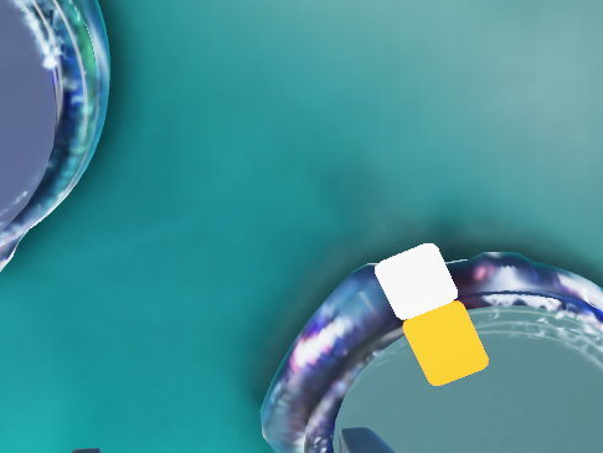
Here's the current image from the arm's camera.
Input: Move the end effector until it points at the point at (489,106) — how far in each direction, sideways and vertical? Tell me briefly.
Output: I'd say 33 mm to the right and 26 mm up.
Input: Must the jaws be moved left so they line up with the point at (454,39)?
Output: Nope.
Input: Can you tell me how I should move the hand, sideways, vertically and forward or back, to get to the point at (318,109)? Tell me briefly.
Output: Travel 13 mm to the right, 25 mm up and 35 mm forward.
Input: Checking: how far is the point at (454,39) from my camera right now? Tell me briefly.
Output: Depth: 130 mm.
Input: From where this photo was taken, how far away is the point at (489,106)? Tell me briefly.
Output: It's roughly 134 mm from the lens.
